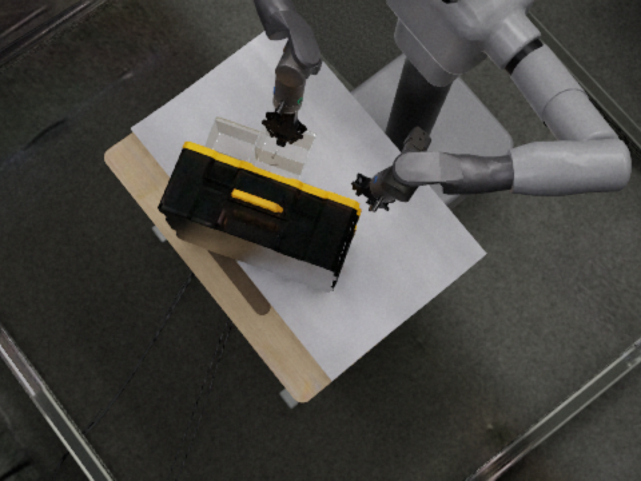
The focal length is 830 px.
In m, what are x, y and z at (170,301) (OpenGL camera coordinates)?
(-0.496, -0.201, -2.744)

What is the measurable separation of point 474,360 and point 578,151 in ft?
4.838

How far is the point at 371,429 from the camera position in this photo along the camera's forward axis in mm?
2659

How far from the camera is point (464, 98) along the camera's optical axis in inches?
103.23

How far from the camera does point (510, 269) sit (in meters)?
2.774

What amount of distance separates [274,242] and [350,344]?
399mm

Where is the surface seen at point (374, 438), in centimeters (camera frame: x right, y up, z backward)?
(17.3, -63.5, -265.3)

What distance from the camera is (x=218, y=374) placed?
2.694 meters

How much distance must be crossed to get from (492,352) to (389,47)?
1.123 meters

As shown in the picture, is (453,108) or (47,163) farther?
(47,163)

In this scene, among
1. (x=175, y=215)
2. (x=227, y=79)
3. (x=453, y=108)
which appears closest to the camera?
(x=175, y=215)

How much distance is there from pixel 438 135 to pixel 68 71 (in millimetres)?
1319

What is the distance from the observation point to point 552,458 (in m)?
2.643

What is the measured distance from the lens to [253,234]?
5.577 feet

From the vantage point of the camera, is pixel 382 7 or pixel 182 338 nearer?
pixel 182 338

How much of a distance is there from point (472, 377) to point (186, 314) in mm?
958

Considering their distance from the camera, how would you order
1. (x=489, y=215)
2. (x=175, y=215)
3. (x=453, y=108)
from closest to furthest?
1. (x=175, y=215)
2. (x=453, y=108)
3. (x=489, y=215)

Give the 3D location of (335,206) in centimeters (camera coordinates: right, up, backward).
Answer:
(3.2, 7.0, -171.6)

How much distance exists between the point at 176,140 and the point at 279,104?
577mm

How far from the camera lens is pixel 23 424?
8.719ft

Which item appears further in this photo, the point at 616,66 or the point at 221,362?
the point at 616,66

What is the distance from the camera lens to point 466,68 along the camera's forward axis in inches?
66.21

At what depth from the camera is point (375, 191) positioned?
1.475 metres
